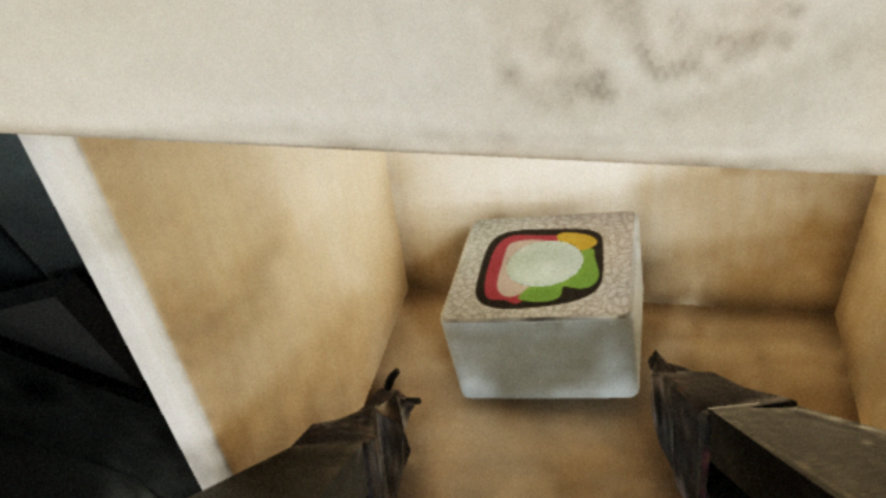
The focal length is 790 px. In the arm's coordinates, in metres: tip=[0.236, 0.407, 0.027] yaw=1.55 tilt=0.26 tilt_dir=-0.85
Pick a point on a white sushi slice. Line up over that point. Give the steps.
White sushi slice: pixel (512, 290)
Going straight down, the gripper lands at: (538, 366)
Error right in the image: about -0.006 m
Error up in the image: about 0.011 m
Image right, in the arm's axes = (cos(yaw), sin(yaw)) = (cos(1.55), sin(1.55)) = (0.021, 1.000)
Image up, in the arm's axes = (-sin(yaw), cos(yaw)) = (-1.000, 0.021)
Move = error right * image right + error up * image up = -0.006 * (0.021, 1.000) + 0.011 * (-1.000, 0.021) = (-0.011, -0.006) m
Goal = tip + move = (0.236, 0.407) + (-0.011, -0.006) = (0.225, 0.401) m
Length of the move = sqrt((-0.011)^2 + (-0.006)^2) = 0.013 m
Already lined up (within 0.02 m)? 0.013 < 0.02, so yes
